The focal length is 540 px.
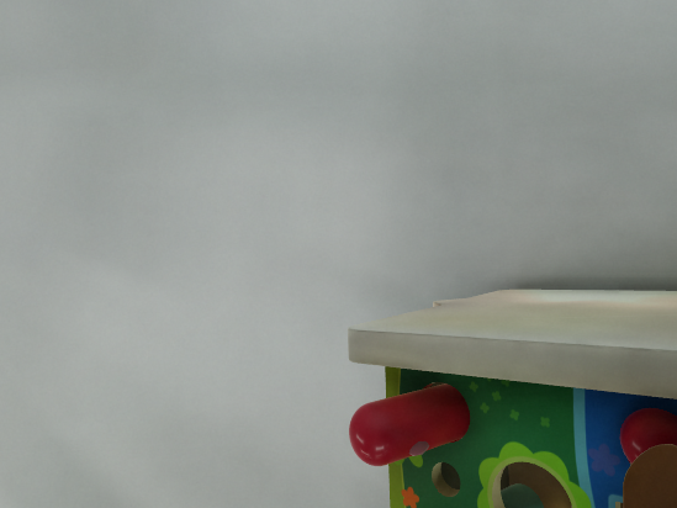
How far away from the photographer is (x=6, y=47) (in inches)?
27.84

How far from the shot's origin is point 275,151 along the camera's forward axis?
0.391 m

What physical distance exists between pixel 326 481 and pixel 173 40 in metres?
0.375

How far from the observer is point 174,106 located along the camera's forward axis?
473mm

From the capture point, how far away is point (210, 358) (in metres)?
0.447

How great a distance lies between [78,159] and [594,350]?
1.911 ft

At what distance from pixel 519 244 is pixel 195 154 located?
0.289 metres

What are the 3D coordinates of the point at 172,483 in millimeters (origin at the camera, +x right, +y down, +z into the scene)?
(-138, 194, 486)

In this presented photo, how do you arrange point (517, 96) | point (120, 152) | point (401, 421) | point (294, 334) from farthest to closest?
point (120, 152) > point (294, 334) > point (517, 96) > point (401, 421)

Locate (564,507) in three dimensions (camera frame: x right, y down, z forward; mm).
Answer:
(101, 112, 238)

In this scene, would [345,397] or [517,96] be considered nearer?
[517,96]

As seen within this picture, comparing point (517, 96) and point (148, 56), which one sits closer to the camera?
point (517, 96)

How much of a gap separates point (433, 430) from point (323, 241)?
0.213 m

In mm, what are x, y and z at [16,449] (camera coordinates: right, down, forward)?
(-379, 231, 701)

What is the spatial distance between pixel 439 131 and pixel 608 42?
0.098 m

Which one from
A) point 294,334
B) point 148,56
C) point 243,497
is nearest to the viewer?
point 294,334

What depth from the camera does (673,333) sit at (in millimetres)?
129

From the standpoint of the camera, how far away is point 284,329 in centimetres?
39.0

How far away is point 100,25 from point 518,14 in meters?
0.447

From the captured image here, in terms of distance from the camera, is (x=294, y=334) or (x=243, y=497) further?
(x=243, y=497)

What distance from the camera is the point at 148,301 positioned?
1.657 feet

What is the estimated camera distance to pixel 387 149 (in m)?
0.326

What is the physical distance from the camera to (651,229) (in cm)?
23.0
